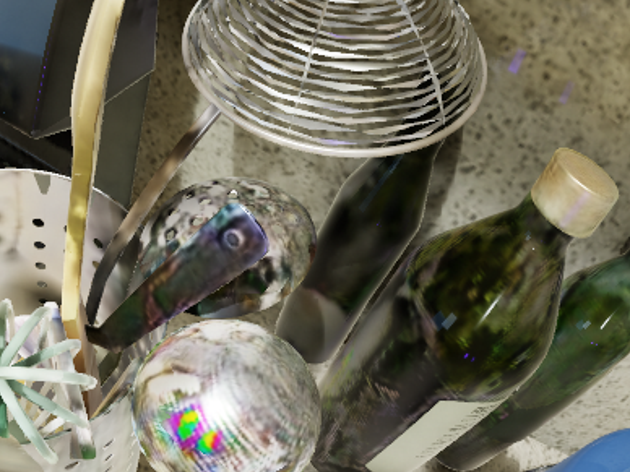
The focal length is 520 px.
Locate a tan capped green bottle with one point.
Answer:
[440,372]

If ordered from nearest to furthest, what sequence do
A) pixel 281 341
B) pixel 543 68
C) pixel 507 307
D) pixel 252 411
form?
pixel 252 411 → pixel 281 341 → pixel 507 307 → pixel 543 68

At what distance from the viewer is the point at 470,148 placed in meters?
0.291

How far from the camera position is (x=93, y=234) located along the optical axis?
0.210 meters

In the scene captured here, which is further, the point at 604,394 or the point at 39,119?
the point at 604,394

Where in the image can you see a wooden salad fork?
(86, 125)

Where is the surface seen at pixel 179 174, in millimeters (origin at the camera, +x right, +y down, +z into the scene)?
(-102, -46, 378)

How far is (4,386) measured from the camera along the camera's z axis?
8.3 centimetres

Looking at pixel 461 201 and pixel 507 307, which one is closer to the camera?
pixel 507 307

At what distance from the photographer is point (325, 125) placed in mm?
182

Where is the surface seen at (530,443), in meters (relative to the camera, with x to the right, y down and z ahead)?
(0.190, 0.182, 0.404)

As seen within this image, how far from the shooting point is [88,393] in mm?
182

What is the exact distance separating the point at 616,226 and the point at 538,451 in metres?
0.227

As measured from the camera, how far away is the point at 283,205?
188 mm

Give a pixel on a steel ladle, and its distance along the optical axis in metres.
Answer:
(198, 430), 0.125 metres

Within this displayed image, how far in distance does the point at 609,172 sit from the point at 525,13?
0.340 ft

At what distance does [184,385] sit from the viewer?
0.130 meters

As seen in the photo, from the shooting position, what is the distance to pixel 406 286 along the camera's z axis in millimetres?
243

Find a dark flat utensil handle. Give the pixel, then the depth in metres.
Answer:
(159,299), 0.157 metres

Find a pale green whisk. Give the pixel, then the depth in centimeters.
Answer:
(5,369), 8.2 centimeters

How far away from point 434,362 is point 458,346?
0.59 inches
